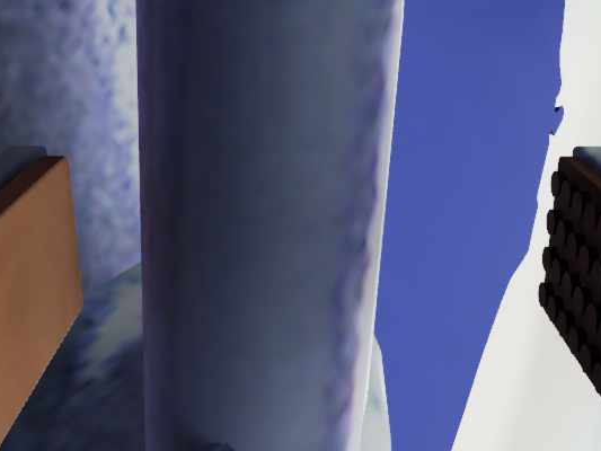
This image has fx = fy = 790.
[request] camera distance: point (42, 283) less than point (420, 309)?
[reply] Yep
[request] Find the real distance, not the image one, between point (438, 230) and point (581, 382). Give it in cm. Reply in plain English.
[reply] distance from point (438, 230) to point (581, 382) is roughly 25.5 cm
[request] How far does the camera sit from point (142, 238) (cm)? Reply in plain English.
[reply] The estimated depth of point (142, 238) from the camera is 10.0 cm.
